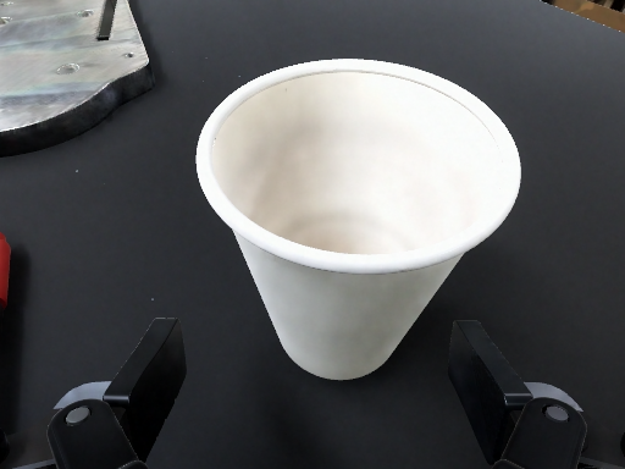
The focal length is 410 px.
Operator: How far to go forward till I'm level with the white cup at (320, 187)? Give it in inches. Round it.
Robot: 2 in
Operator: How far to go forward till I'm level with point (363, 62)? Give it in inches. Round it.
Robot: 1 in
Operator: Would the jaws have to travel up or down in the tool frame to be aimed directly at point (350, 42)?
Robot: up
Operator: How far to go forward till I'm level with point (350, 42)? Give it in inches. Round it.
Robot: 12 in
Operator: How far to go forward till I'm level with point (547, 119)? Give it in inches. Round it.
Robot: 7 in
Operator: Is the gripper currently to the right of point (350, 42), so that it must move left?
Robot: no
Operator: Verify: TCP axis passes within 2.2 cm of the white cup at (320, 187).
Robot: no
